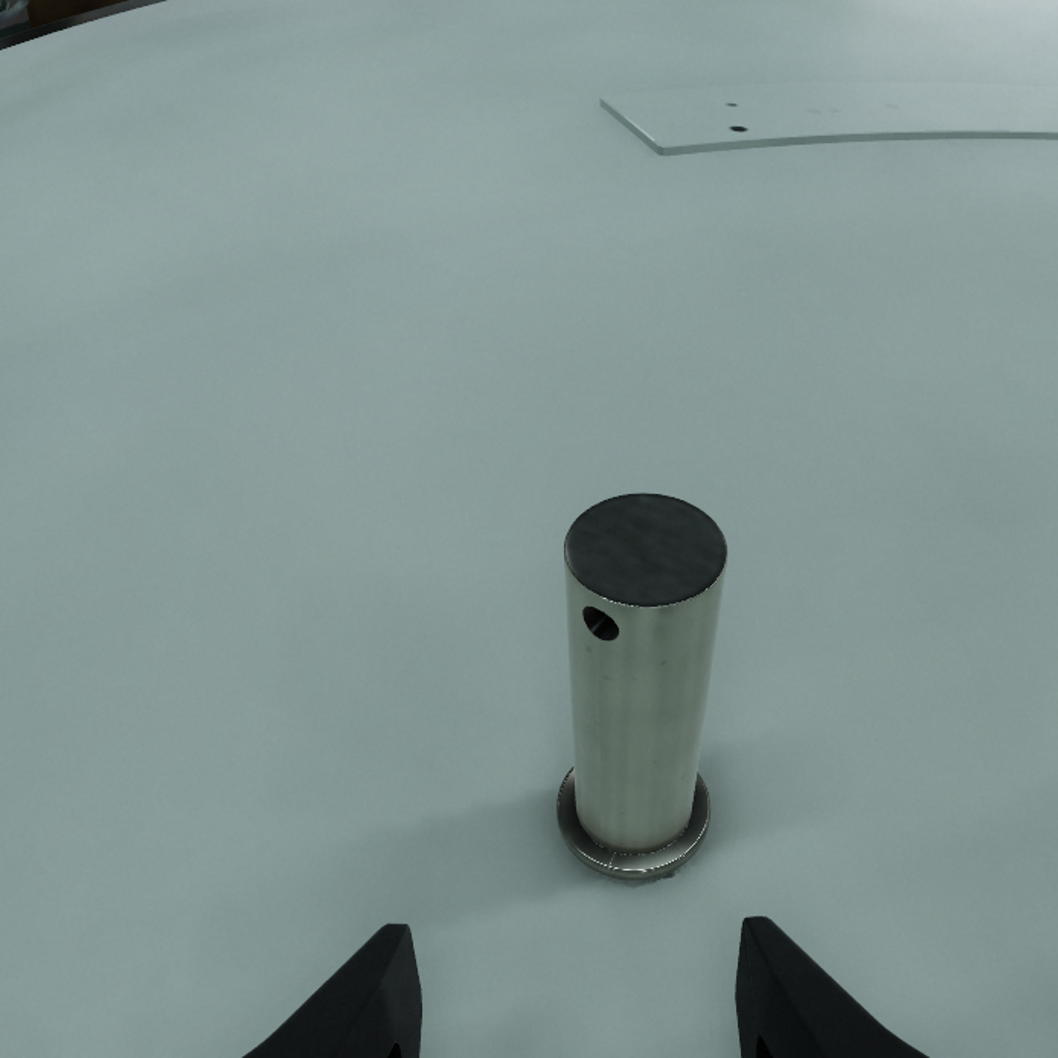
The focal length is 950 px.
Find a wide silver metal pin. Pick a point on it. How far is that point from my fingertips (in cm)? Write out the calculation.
Where the fingertips would meet: pixel (577, 959), depth ≈ 11.2 cm
Wide silver metal pin: pixel (663, 567), depth ≈ 11.1 cm
Ahead = object depth − fingertip depth = 11.1 − 11.2 = -0.1 cm
Right of the fingertips ≈ 1.0 cm
Down from the fingertips ≈ -4.8 cm
Straight-line distance = √(ahead² + right² + down²) = √((-0.1)² + 1.0² + (-4.8)²) = 4.9 cm
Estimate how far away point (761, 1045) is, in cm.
10.0
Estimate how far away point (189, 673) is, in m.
0.180
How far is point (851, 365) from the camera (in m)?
0.253
